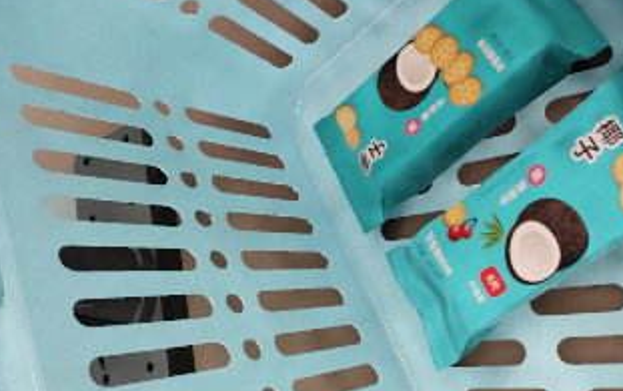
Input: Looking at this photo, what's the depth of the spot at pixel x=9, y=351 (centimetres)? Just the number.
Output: 17.8
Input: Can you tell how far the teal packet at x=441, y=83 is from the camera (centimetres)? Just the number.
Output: 24.5
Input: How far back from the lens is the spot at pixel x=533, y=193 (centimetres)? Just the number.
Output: 21.4
